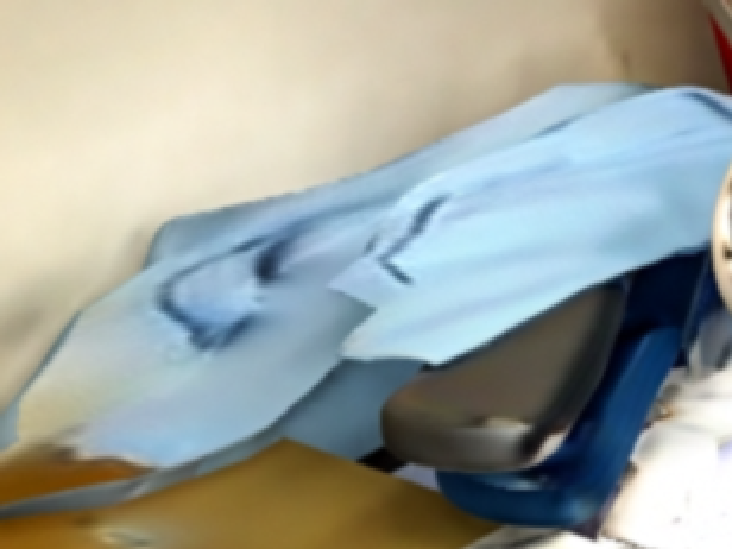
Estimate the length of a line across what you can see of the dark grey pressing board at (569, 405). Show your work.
True span ≈ 14.5 cm
Opposite edges: (530, 318), (609, 494)
Span in the image = √((609 - 530)² + (494 - 318)²) = 193 px
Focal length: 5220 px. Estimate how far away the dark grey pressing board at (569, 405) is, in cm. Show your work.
Distance = focal length · true span / span in the image = 5220 · 14.5 / 193 = 392.2 cm
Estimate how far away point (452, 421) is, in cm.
378.1
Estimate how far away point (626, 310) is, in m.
4.120
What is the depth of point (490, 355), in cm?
388.4
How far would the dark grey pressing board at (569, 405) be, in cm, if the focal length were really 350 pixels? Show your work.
Distance = focal length · true span / span in the image = 350 · 14.5 / 193 = 26.3 cm
